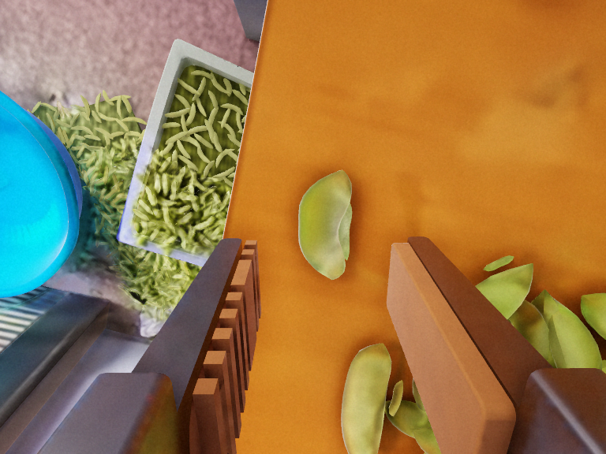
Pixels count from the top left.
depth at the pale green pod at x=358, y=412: 10.2 centimetres
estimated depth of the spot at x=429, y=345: 4.9 centimetres
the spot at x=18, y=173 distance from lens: 83.1 centimetres
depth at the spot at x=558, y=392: 3.0 centimetres
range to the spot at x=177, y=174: 69.4 centimetres
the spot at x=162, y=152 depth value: 68.4 centimetres
